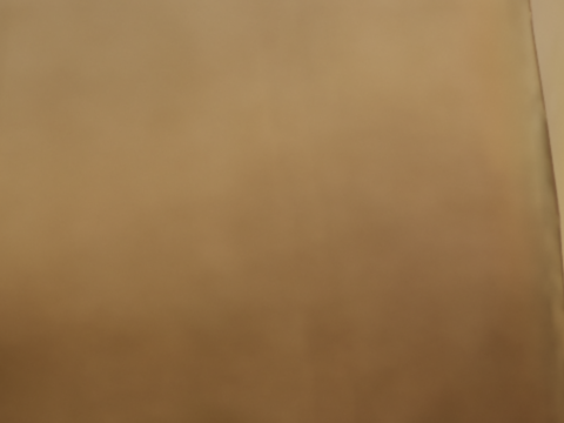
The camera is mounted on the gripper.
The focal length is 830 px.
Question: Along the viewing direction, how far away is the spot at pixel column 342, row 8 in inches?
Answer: 4.0

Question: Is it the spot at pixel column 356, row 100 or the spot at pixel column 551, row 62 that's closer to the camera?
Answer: spot at pixel column 356, row 100

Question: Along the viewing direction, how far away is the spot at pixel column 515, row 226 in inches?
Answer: 3.7

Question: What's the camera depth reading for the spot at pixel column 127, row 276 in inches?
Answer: 3.6

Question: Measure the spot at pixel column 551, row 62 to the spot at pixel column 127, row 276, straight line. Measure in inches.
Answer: 2.9

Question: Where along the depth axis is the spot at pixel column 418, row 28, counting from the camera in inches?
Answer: 3.9

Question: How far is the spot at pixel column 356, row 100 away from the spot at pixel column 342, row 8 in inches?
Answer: 0.5

